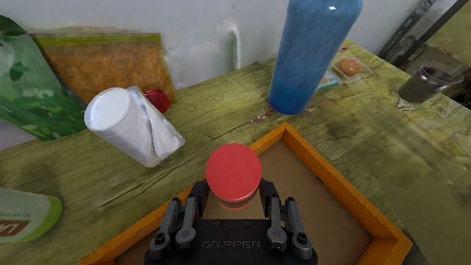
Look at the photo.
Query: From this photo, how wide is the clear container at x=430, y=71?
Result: around 3.0 in
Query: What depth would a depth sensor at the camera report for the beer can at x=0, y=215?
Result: around 8.1 in
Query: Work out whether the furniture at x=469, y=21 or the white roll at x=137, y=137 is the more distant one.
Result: the furniture
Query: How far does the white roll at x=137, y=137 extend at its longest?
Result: around 6.4 in
